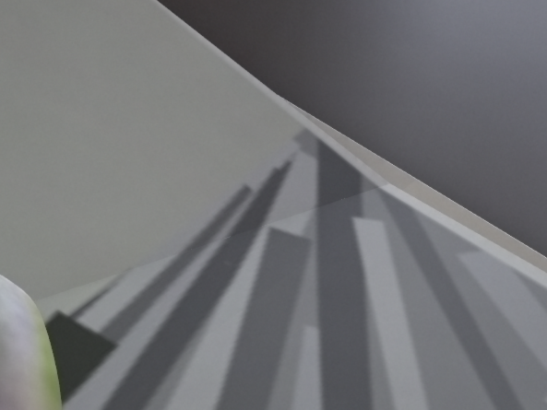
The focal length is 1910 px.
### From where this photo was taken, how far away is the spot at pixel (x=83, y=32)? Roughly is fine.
approximately 0.46 metres

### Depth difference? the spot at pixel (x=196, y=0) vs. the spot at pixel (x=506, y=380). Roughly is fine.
approximately 0.11 metres

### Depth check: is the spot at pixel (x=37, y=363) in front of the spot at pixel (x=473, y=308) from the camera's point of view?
yes

